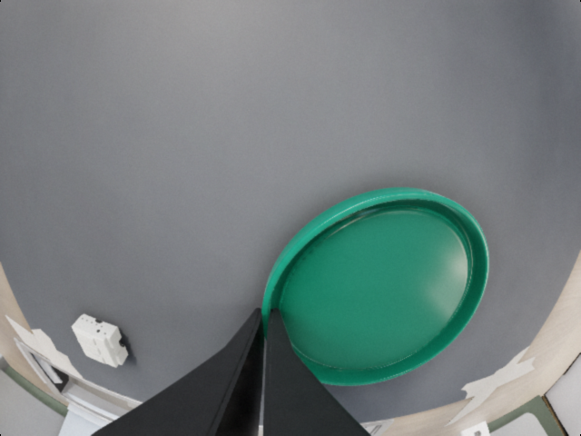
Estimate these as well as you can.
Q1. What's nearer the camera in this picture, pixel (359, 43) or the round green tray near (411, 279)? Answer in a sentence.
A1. Out of pixel (359, 43) and the round green tray near (411, 279), closest to the camera is pixel (359, 43).

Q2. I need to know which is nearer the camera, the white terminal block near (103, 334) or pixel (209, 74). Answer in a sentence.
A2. The nearer to the camera, of the white terminal block near (103, 334) and pixel (209, 74), is pixel (209, 74).

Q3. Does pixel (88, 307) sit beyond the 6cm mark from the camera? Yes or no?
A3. Yes

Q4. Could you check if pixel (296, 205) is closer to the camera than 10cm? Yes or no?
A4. Yes

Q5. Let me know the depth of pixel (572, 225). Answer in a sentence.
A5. Pixel (572, 225) is at a depth of 8.1cm.

